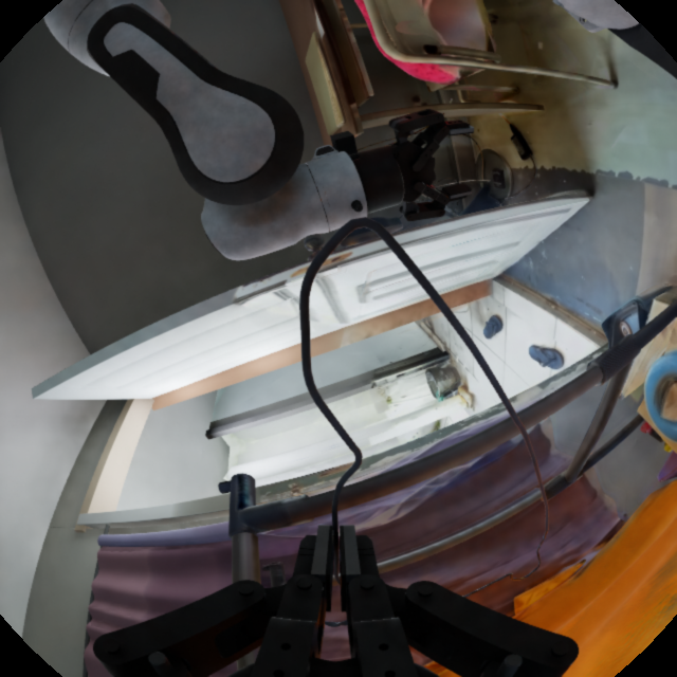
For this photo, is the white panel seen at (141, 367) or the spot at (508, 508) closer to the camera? the spot at (508, 508)
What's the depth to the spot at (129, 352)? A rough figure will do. 67 cm
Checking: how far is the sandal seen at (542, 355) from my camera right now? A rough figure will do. 122 cm
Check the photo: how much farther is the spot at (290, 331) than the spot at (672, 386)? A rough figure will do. 85 cm
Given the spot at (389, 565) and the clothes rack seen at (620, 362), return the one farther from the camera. the spot at (389, 565)
